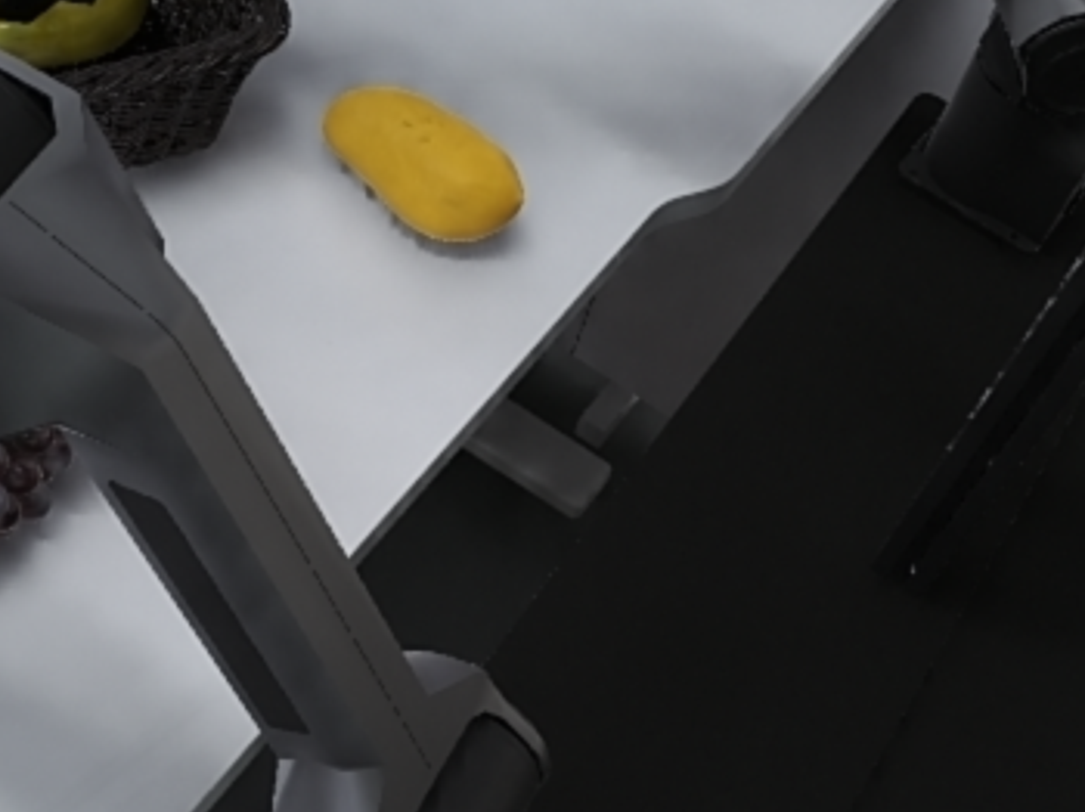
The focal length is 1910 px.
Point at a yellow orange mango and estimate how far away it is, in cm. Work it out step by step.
Location: (466, 172)
Edge pixels: (356, 90), (498, 232)
Apparent size = √((498 − 356)² + (232 − 90)²) = 201 px
True size ≈ 11.1 cm
Depth = focal length × true size ÷ apparent size = 1910 × 11.1 ÷ 201 = 105.5 cm
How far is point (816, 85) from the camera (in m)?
1.201
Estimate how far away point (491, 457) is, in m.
1.860
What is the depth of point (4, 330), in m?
0.520
